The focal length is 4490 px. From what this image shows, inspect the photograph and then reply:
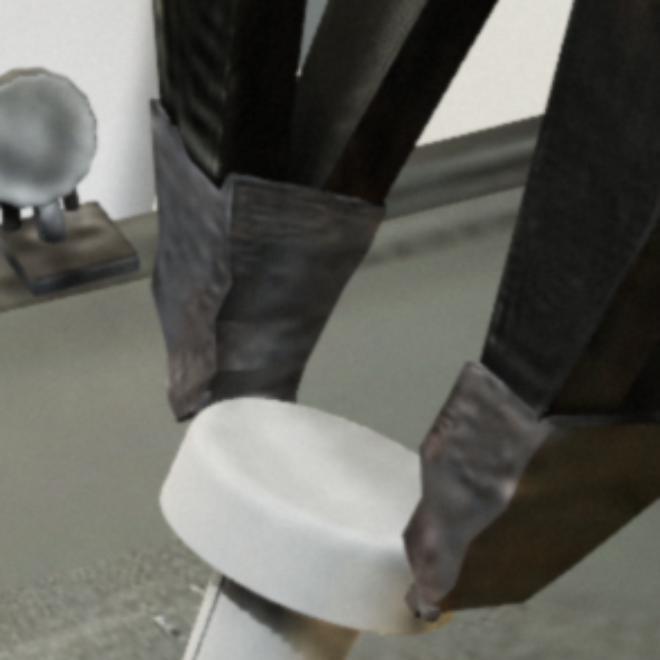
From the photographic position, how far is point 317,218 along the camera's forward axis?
47.0cm

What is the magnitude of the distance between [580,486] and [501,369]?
0.01m

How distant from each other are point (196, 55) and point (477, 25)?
0.111 ft

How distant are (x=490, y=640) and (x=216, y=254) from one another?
374 mm

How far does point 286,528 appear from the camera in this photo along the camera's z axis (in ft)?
1.46

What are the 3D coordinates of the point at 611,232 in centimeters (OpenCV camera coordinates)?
(2.6, -0.9, 41.2)

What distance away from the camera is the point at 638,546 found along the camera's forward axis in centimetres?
85.3

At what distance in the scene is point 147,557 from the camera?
0.85 metres

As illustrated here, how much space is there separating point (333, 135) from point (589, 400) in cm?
5.8

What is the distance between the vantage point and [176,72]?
463 mm

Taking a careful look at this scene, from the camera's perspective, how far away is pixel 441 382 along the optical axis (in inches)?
35.25

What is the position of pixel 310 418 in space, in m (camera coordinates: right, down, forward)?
(-0.002, 0.009, 0.471)

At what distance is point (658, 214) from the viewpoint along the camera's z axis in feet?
1.33

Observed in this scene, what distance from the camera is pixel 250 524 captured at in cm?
44.7
